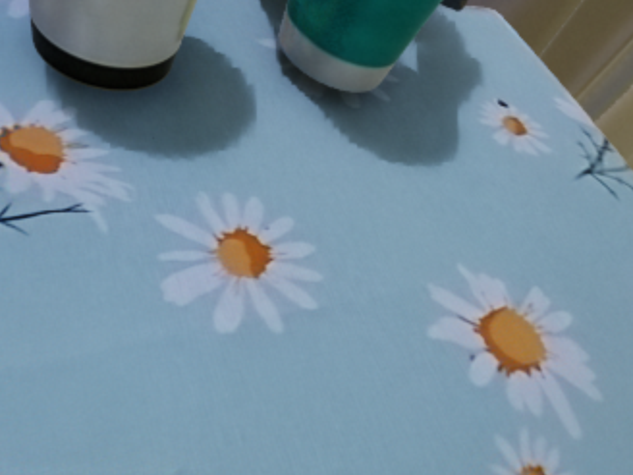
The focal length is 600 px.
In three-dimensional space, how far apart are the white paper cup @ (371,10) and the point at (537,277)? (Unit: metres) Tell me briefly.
About 0.129m, straight-line.
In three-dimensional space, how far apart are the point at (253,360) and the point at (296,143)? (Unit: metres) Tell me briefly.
About 0.101m, straight-line.
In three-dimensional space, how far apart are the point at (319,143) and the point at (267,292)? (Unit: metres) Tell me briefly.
About 0.082m, straight-line.
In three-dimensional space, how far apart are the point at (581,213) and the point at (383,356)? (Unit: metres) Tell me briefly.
About 0.151m, straight-line.
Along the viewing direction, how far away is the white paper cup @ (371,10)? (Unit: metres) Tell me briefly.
Looks like 0.231m.
